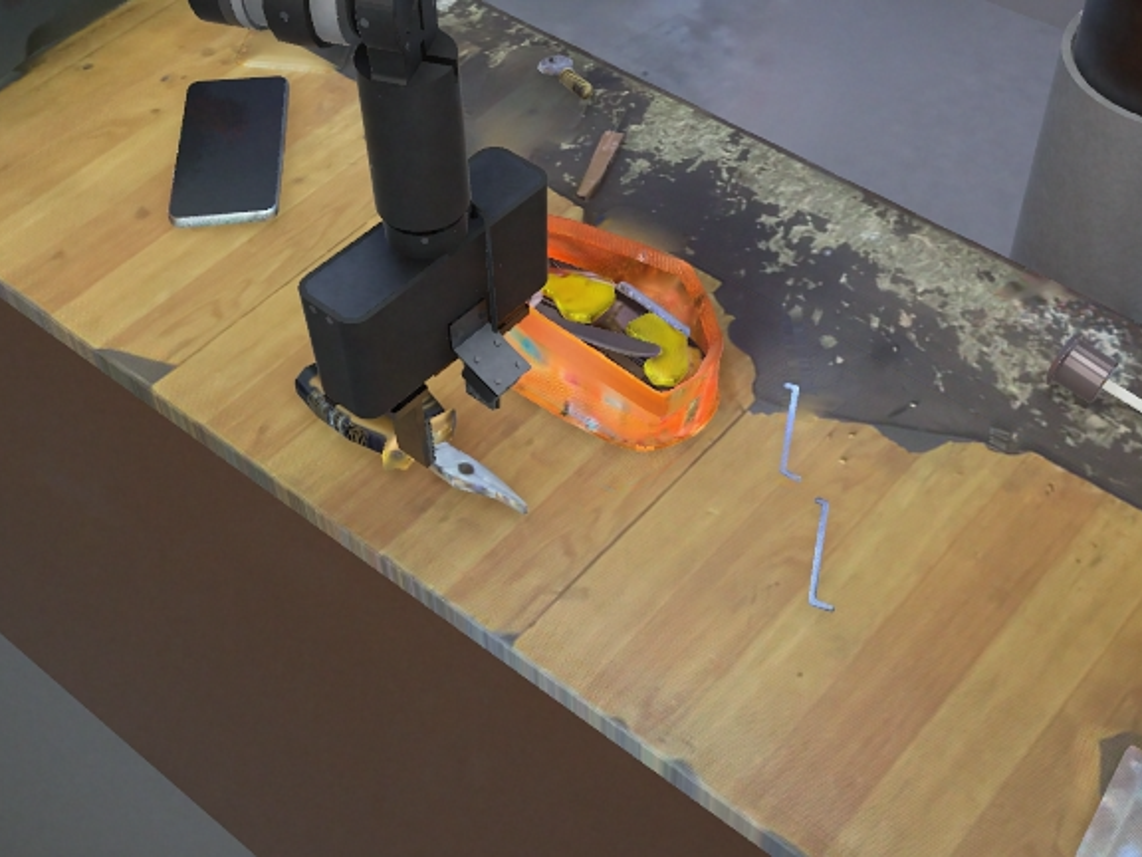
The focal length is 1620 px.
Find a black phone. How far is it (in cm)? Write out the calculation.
Pixel: (223, 125)
Endpoints: (178, 147), (283, 156)
Span in pixels = sqrt((283 - 178)**2 + (156 - 147)**2) = 105 px
True span ~ 7.8 cm
Depth = focal length * true span / span in pixels = 1620 * 7.8 / 105 = 120.3 cm
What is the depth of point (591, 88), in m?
1.200
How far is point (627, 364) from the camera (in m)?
1.008
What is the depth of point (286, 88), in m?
1.206
